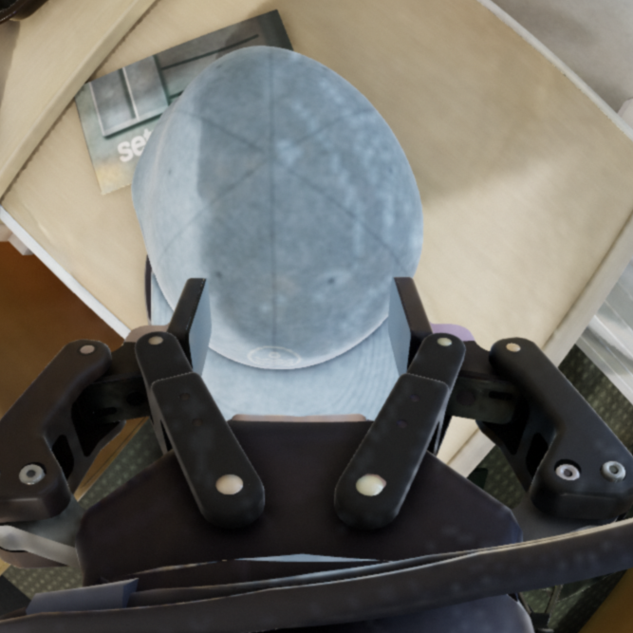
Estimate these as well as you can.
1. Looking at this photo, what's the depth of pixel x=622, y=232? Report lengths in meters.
0.334
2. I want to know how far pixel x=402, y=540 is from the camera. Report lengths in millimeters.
86
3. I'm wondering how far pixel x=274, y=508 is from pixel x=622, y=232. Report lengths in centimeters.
34.6
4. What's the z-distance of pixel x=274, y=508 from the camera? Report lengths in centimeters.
9.2
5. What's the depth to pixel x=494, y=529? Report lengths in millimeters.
87
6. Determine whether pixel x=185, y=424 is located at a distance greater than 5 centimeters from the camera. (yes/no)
yes
